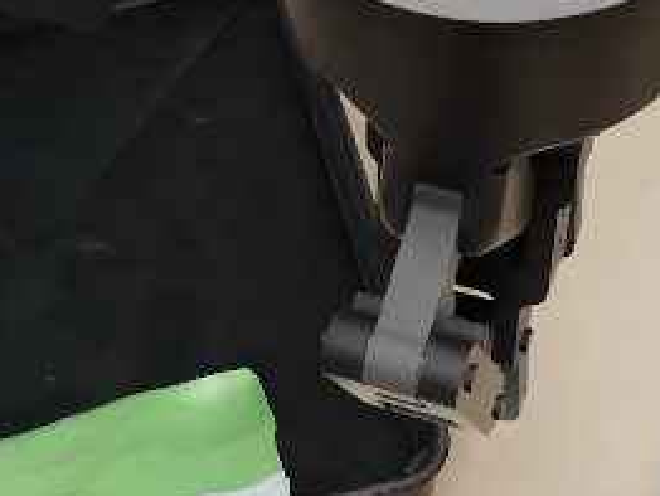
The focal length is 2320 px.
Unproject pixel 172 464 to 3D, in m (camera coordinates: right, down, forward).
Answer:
(-0.043, 0.059, 0.636)

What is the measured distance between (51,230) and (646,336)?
22.9 cm

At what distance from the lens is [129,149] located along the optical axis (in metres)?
0.909

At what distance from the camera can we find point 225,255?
2.873 ft

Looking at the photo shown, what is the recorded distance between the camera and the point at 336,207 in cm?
88.6

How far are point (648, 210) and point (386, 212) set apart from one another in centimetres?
50.5

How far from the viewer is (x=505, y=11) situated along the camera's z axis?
1.074 ft

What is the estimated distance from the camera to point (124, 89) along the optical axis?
92.7 centimetres

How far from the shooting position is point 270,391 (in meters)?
0.838

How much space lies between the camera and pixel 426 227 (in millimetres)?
392

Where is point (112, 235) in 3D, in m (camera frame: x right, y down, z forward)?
(-0.083, -0.005, 0.885)

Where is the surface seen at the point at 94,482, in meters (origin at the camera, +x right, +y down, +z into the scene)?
(-0.064, 0.064, 0.640)

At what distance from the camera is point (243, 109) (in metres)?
0.917

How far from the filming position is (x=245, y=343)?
85.1 centimetres
